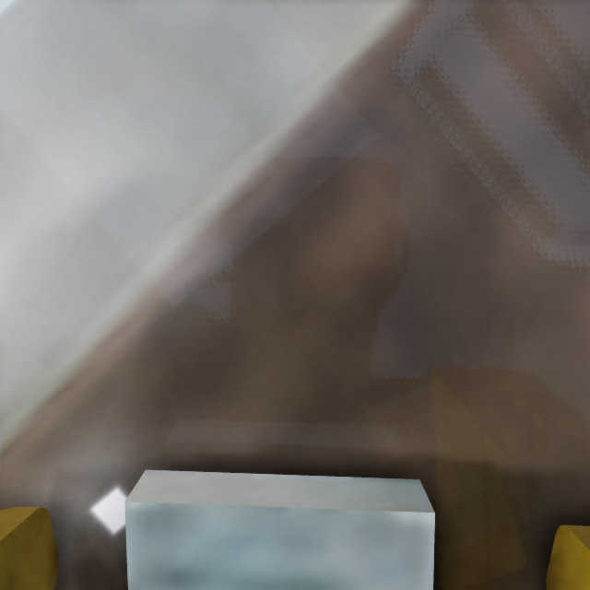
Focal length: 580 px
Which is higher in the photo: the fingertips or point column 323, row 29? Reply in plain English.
Point column 323, row 29 is higher in the photo.
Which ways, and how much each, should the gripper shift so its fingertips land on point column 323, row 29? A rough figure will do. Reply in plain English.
To touch point column 323, row 29, the robot must shift its gripper 0 inches to the right, 3 inches up and 1 inch forward.
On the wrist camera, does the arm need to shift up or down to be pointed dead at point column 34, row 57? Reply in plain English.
In the wrist camera image, pointing straight at point column 34, row 57 requires the gripper to move up.
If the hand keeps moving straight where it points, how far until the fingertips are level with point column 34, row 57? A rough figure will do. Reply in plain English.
Along the gripper's pointing direction, point column 34, row 57 lies ahead of the fingertips by 1 inch.
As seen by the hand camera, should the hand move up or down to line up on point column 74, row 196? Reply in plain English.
To line up on point column 74, row 196, the camera view shows the gripper should go up.
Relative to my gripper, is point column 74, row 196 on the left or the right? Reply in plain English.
Point column 74, row 196 lies to the gripper's left.
